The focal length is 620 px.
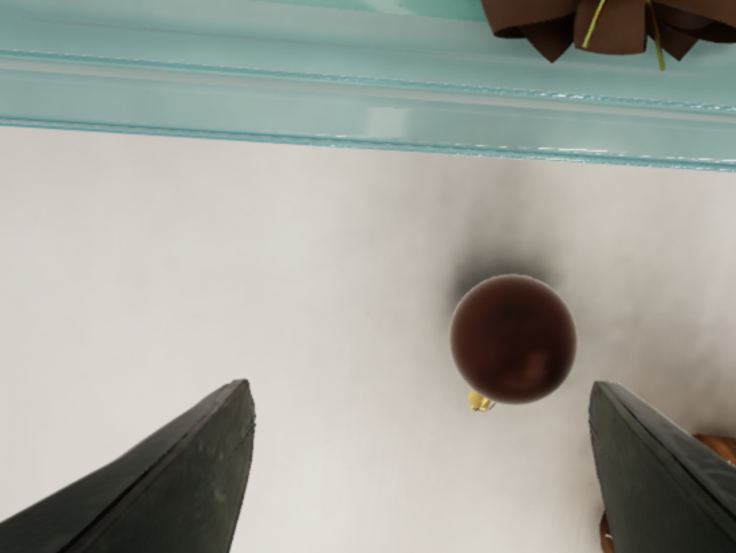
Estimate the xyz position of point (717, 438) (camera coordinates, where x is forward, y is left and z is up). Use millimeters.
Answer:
(279, -161, -74)

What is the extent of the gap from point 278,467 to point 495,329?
0.407ft

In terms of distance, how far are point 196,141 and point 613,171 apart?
16.0 centimetres

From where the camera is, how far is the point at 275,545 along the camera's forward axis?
29.9 centimetres

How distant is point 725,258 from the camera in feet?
0.825

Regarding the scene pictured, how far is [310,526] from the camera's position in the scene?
0.296 m

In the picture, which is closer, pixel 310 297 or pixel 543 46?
pixel 543 46

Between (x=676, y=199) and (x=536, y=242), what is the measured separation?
0.197ft

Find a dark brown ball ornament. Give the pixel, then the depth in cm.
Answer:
[507, 336], 21.4 cm

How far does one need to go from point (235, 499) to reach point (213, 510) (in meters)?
0.010

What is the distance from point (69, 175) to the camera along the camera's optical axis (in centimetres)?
23.6

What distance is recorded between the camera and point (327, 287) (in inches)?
9.98

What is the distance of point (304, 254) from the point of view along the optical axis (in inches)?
9.77

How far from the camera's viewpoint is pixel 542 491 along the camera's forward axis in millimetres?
293

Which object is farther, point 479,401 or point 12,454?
point 12,454

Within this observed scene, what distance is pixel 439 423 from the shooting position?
0.912 feet

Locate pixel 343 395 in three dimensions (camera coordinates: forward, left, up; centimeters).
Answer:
(27.2, 0.9, -4.9)

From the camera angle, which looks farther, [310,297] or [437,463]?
[437,463]
